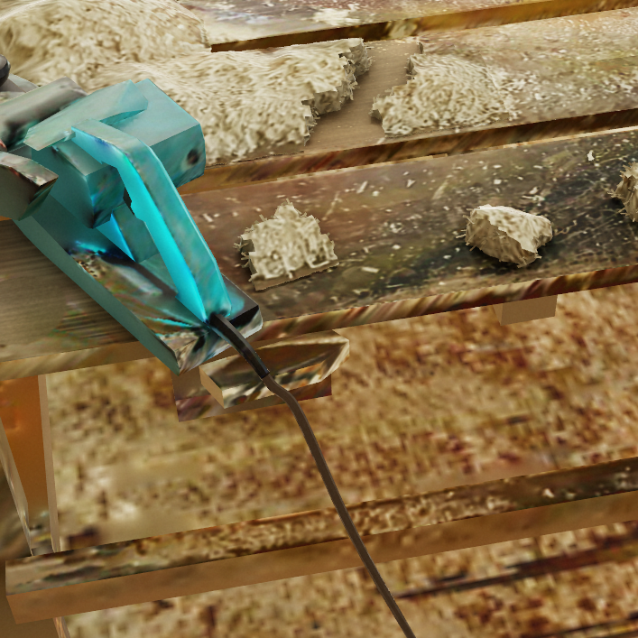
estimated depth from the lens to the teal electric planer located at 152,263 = 3.8 feet
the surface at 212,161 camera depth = 4.2 feet
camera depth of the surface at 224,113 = 4.3 feet
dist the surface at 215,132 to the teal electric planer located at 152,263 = 0.6 feet
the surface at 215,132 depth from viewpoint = 4.2 feet
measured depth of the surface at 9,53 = 4.4 feet
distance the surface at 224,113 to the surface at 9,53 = 0.8 feet
